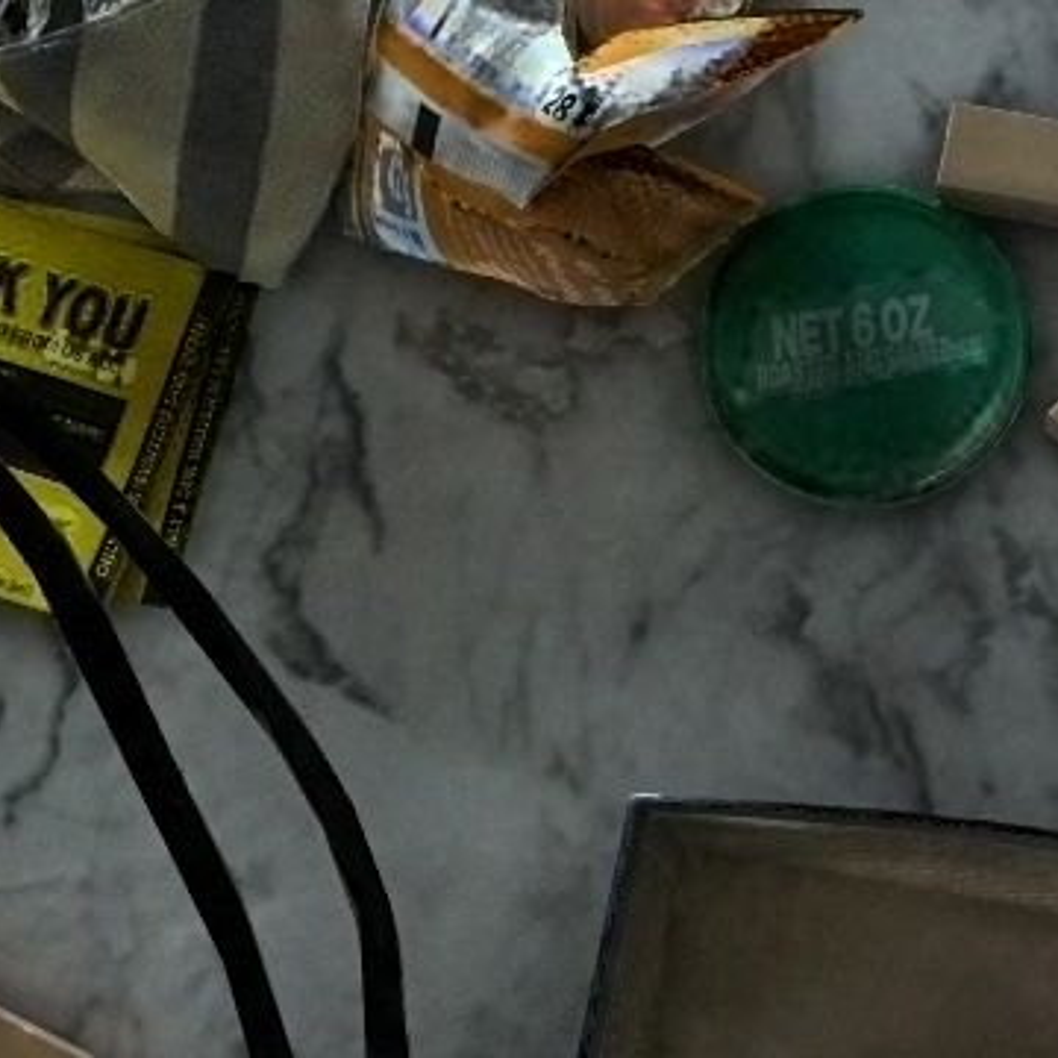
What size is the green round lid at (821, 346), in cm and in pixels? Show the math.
True size ≈ 8.7 cm
Edge pixels: (699, 346), (1031, 346)
Apparent size = 1031 - 699 = 332 px
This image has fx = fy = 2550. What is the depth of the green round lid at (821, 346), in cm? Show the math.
Distance = focal length * true size / apparent size = 2550 * 8.7 / 332 = 66.8 cm
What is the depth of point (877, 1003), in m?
0.636
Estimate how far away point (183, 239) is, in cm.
68.3
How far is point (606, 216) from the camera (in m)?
0.632
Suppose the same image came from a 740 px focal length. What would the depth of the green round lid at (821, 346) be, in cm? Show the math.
Distance = focal length * true size / apparent size = 740 * 8.7 / 332 = 19.4 cm
